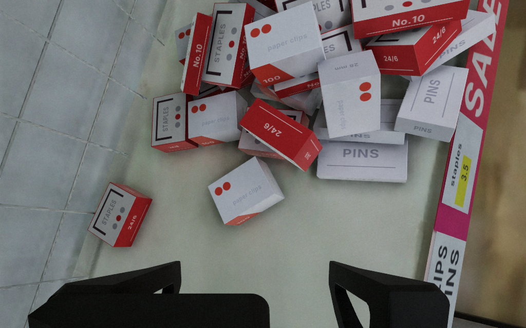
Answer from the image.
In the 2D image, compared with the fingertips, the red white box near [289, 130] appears higher.
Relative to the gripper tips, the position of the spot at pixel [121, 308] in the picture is lower.
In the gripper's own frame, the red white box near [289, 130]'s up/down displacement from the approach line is 76 mm up.
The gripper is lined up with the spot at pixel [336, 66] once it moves 54 mm to the right and 119 mm up.
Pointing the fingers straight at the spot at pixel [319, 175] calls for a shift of 51 mm to the right and 37 mm up.
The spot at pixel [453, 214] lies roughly 160 mm from the fingertips.
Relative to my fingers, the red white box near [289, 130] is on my right.
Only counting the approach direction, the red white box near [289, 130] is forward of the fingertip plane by 58 mm.
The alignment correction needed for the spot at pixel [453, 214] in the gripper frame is 147 mm to the right and 12 mm up.
